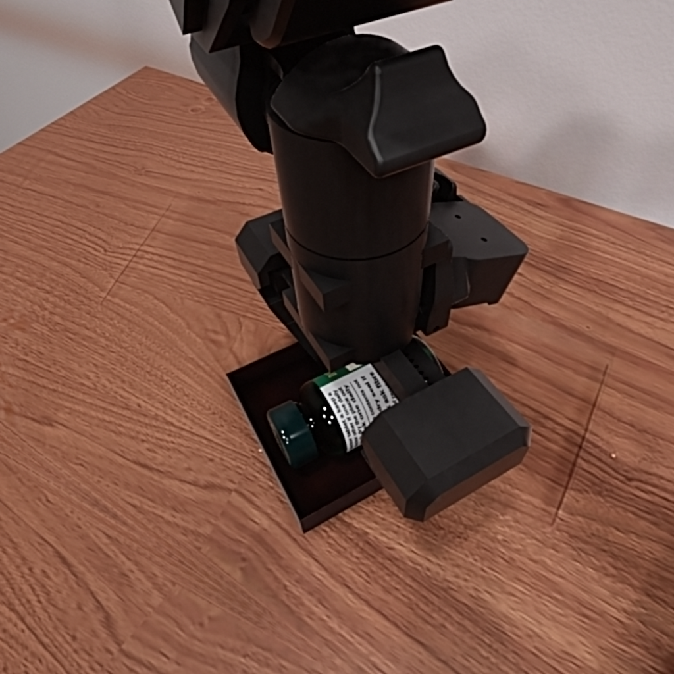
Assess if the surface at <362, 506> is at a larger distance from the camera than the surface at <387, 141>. Yep
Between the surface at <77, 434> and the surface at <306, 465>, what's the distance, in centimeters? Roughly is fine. Approx. 16 centimetres
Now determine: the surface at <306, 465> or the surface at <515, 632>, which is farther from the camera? The surface at <306, 465>
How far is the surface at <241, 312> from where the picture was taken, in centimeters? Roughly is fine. Approx. 41 centimetres
